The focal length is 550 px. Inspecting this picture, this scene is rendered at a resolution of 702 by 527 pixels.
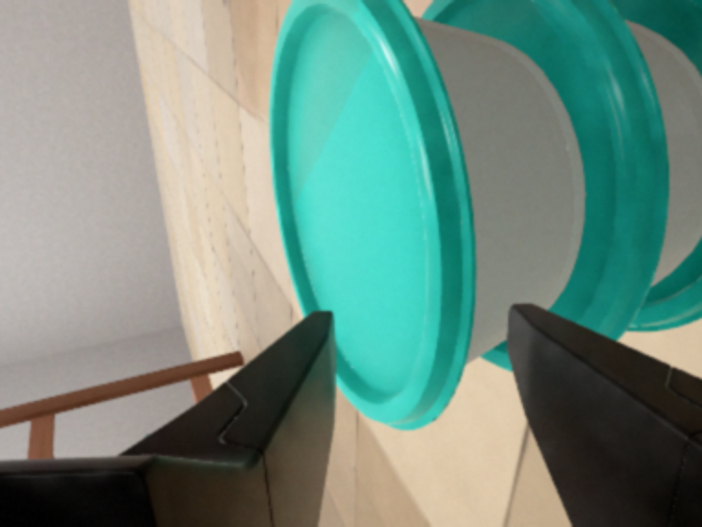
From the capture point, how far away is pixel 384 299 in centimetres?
16.5

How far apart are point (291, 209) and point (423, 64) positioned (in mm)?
127

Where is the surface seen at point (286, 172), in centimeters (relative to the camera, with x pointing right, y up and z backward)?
(-2.7, 3.8, -23.3)

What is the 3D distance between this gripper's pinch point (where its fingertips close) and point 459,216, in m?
0.027

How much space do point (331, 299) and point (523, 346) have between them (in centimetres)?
12.2

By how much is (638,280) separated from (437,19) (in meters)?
0.118

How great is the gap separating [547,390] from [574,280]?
0.090 metres

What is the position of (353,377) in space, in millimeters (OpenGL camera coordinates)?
(1, -41, -199)

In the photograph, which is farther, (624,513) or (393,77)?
(393,77)

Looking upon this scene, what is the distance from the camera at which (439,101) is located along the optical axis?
116mm

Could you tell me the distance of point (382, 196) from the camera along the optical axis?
153 mm

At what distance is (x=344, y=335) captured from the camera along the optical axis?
0.677ft

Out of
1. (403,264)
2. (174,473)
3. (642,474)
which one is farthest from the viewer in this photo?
(403,264)

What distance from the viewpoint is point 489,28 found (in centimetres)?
18.3

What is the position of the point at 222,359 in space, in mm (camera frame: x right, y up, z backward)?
(-472, -352, -2018)

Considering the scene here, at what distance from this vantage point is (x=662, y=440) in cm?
6.0

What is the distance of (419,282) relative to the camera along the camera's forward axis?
142mm

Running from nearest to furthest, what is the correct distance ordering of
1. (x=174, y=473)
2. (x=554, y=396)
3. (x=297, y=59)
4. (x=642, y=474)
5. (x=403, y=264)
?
(x=174, y=473) < (x=642, y=474) < (x=554, y=396) < (x=403, y=264) < (x=297, y=59)

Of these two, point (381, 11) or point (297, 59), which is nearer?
point (381, 11)

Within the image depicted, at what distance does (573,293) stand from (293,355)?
11.7 centimetres

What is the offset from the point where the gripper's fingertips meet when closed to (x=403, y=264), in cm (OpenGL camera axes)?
(0.0, 1.4, -4.1)

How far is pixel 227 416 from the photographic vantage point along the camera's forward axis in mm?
64

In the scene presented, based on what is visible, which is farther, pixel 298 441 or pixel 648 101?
pixel 648 101

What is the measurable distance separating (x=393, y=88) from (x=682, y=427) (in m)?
0.090

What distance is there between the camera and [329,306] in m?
0.216

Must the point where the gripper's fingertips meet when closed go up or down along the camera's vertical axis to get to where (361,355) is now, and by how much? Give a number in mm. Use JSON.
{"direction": "down", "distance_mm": 19}

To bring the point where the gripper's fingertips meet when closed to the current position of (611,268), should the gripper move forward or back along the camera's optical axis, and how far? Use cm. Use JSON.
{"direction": "forward", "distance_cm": 3.7}
